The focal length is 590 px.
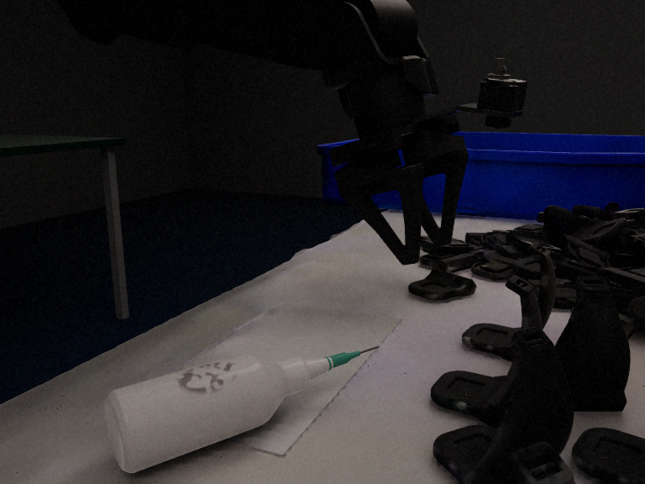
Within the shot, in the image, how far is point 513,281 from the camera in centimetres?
28.0

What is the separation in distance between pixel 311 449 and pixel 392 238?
0.716 feet

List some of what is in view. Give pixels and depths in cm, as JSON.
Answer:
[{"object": "white glue bottle", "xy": [239, 392], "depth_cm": 25.7}]

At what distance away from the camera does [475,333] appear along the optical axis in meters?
0.377

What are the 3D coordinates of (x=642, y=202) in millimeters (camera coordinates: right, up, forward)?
(375, 47, 687)

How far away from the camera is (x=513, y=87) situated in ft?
1.275

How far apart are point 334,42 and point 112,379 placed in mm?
279

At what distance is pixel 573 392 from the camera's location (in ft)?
0.943

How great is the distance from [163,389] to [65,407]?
0.292 feet

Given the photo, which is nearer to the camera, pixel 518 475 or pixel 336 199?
pixel 518 475

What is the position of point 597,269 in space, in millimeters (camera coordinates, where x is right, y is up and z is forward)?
(207, -21, 442)

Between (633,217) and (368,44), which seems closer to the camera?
(368,44)

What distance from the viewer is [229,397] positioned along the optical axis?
0.834 ft

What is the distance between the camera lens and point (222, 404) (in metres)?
0.252

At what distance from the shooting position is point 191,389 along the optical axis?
0.250 meters

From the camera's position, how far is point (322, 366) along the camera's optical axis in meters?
0.294

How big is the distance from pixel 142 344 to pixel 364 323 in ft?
0.485

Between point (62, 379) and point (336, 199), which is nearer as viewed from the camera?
point (62, 379)
